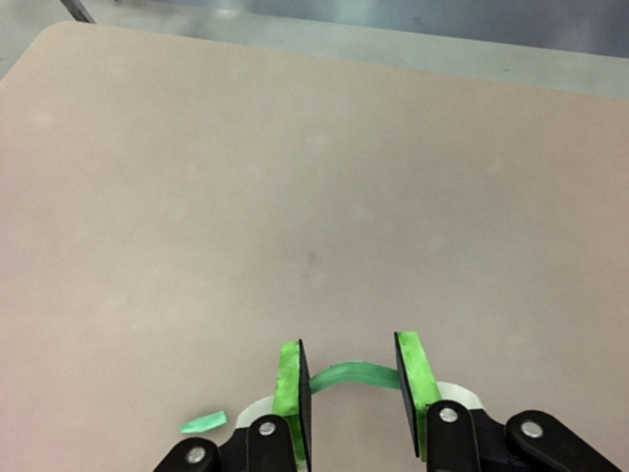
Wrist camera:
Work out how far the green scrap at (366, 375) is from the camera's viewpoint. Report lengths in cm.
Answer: 15.4 centimeters.
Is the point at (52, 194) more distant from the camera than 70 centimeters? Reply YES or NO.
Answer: NO.
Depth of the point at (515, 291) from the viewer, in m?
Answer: 0.232 meters.
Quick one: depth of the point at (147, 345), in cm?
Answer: 24.0 centimeters.
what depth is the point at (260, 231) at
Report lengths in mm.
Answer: 265 millimeters.
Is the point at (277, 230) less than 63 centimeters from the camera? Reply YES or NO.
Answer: YES.
